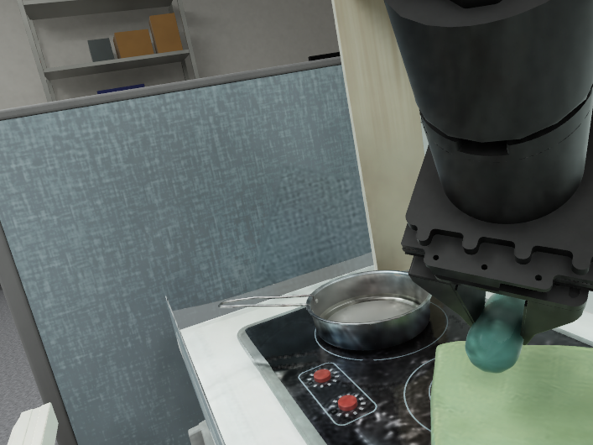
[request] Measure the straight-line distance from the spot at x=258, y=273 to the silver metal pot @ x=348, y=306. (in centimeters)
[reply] roughly 17.0 centimetres
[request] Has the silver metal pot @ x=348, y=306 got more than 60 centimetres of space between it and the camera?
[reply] no
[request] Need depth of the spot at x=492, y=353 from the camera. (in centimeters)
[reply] The depth is 23.2 centimetres.
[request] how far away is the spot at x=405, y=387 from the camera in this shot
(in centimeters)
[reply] Roughly 29.5 centimetres from the viewpoint.
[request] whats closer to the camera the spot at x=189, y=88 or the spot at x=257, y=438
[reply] The nearer one is the spot at x=257, y=438.
